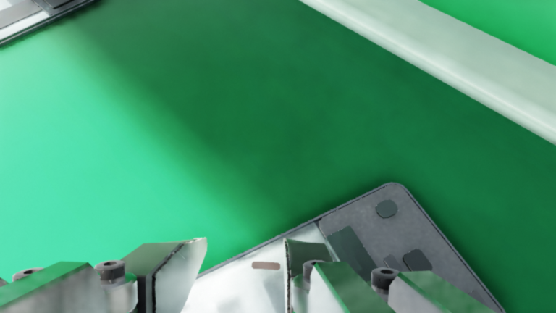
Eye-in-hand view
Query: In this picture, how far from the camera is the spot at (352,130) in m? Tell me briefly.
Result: Maybe 0.193 m.
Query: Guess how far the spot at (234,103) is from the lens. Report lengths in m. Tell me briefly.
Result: I'd say 0.204 m.
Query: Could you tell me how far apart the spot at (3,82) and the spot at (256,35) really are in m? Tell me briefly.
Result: Around 0.162 m, point to point.
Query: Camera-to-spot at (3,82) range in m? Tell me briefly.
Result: Estimated at 0.213 m.
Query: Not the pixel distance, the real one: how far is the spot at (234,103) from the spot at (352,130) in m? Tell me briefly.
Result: The distance is about 0.071 m.
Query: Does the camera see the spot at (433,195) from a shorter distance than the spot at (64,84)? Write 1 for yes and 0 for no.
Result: 1
